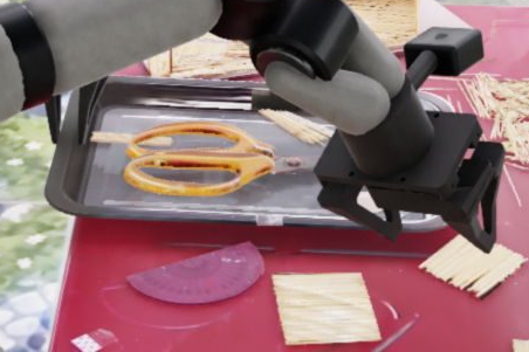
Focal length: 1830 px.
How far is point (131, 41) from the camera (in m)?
1.096
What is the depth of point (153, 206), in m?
1.398
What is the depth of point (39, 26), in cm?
106.9
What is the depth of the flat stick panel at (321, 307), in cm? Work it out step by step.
Real size ≈ 6.6 cm
Edges: (278, 309), (372, 305)
Apparent size = √((372 - 278)² + (309 - 305)²) = 94 px
Depth = focal length × real size / apparent size = 1830 × 6.6 / 94 = 128.5 cm
